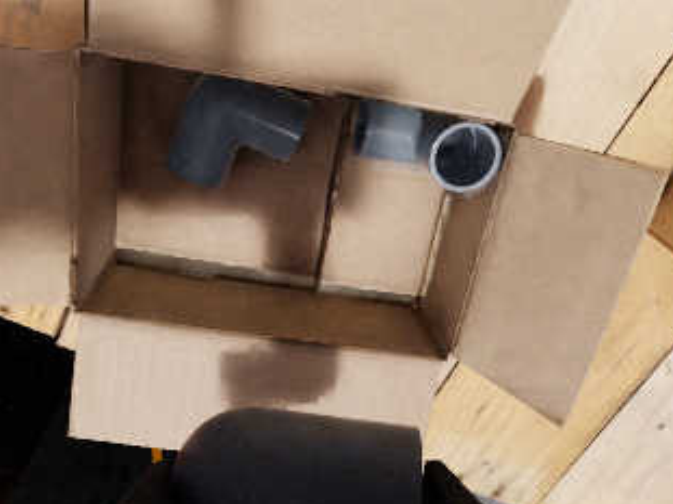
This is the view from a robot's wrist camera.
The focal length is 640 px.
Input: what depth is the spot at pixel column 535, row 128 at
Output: Approximately 28.6 cm.
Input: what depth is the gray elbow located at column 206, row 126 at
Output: Approximately 24.1 cm.
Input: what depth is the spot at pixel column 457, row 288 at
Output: Approximately 26.6 cm.
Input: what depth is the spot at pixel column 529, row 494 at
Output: Approximately 38.3 cm.
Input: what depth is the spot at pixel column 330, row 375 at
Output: Approximately 26.3 cm.
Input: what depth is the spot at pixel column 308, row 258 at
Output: Approximately 29.7 cm.
